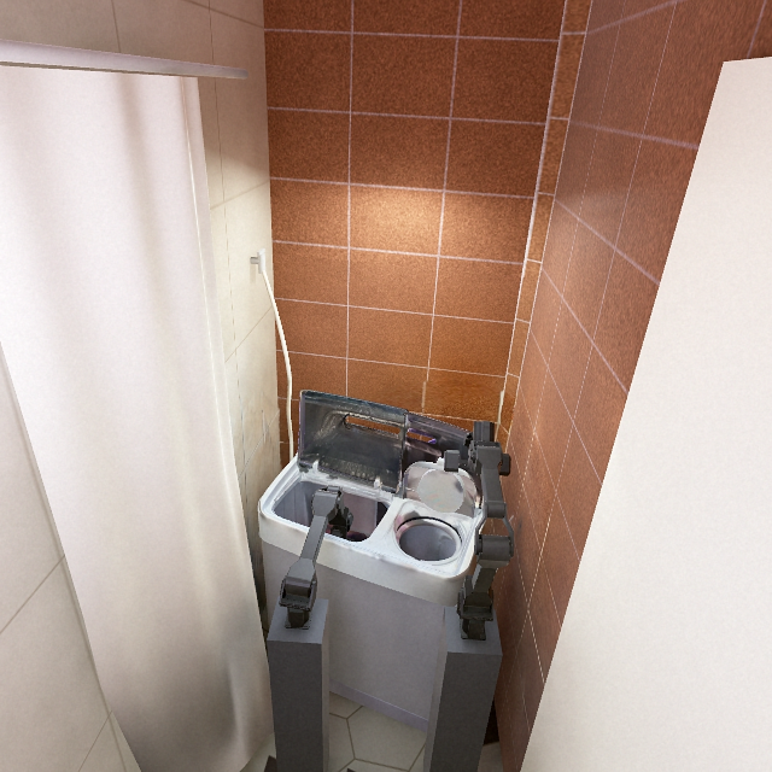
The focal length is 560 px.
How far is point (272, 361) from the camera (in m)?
2.168
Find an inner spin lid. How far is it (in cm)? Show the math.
Position in the image: (427, 474)
Opposite edges: (404, 478), (477, 491)
Span in pixels = sqrt((477 - 404)^2 + (491 - 478)^2) = 74 px
Actual span: about 24.7 cm
Depth = focal length * actual span / span in pixels = 560 * 24.7 / 74 = 186.9 cm
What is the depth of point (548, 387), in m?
1.657
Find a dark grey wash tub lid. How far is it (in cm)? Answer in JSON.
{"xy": [358, 460], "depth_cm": 194.3}
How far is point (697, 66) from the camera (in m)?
0.889
